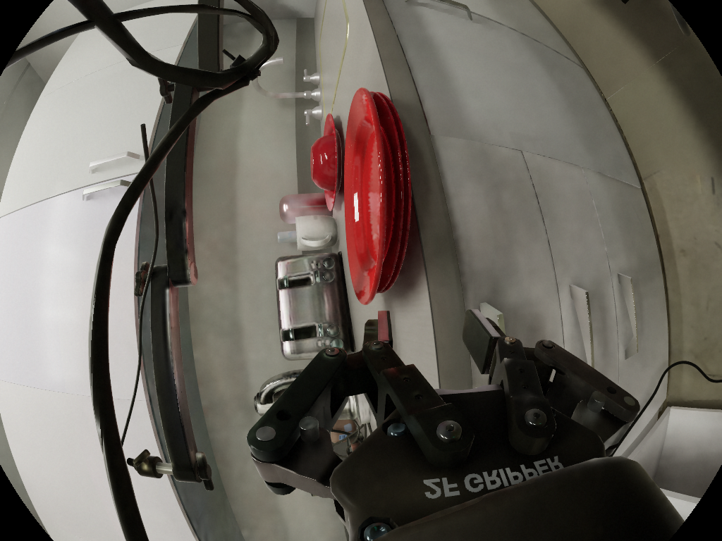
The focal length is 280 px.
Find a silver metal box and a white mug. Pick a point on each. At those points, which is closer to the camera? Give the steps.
Silver metal box: pixel (310, 329), depth ≈ 64.7 cm
White mug: pixel (307, 234), depth ≈ 73.2 cm
Depths: 64.7 < 73.2
Closer to the camera: silver metal box
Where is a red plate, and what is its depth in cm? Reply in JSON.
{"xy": [366, 242], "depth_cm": 39.7}
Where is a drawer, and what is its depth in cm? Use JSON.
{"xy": [596, 319], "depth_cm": 35.2}
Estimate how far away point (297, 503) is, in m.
0.75
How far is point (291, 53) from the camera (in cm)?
105.8
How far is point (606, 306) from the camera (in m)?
0.37
